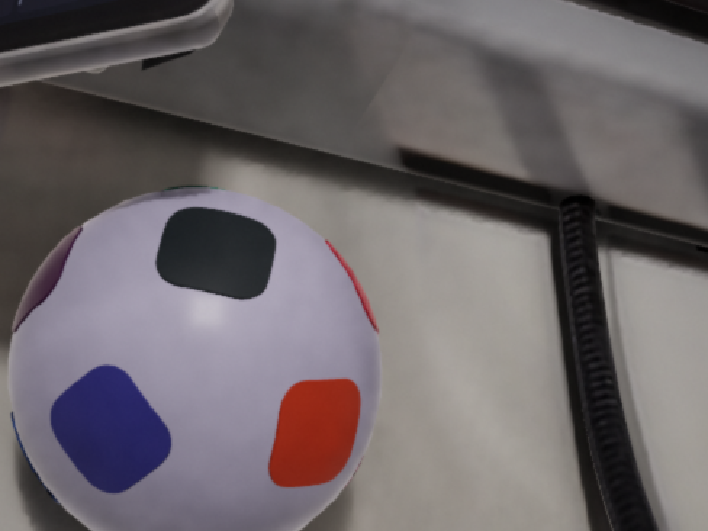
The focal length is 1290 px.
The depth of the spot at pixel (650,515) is 27.3 centimetres.
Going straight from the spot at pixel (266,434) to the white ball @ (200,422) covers 1.1 centimetres.
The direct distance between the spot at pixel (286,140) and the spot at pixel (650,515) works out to 12.2 centimetres.
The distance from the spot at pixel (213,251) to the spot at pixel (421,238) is 12.3 centimetres.
